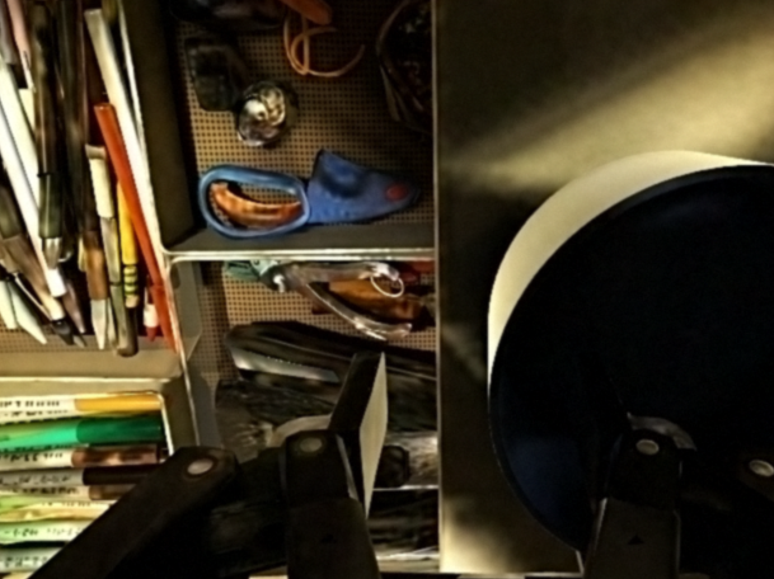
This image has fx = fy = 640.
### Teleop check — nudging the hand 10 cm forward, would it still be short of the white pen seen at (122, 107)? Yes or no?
yes

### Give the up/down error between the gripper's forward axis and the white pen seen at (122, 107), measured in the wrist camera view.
It's 5.3 cm up.

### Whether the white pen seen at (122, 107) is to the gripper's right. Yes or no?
no

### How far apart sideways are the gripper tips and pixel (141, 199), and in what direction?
That's 17.1 cm left.

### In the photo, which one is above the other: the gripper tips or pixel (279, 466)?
The gripper tips appear above pixel (279, 466) in the photo.

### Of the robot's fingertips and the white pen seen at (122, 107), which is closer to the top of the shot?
The white pen seen at (122, 107) is closer to the top edge than the robot's fingertips.

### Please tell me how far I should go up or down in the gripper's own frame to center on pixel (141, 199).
0.6 cm up in the wrist view.

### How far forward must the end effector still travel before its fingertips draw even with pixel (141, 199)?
Estimated 17.5 cm.

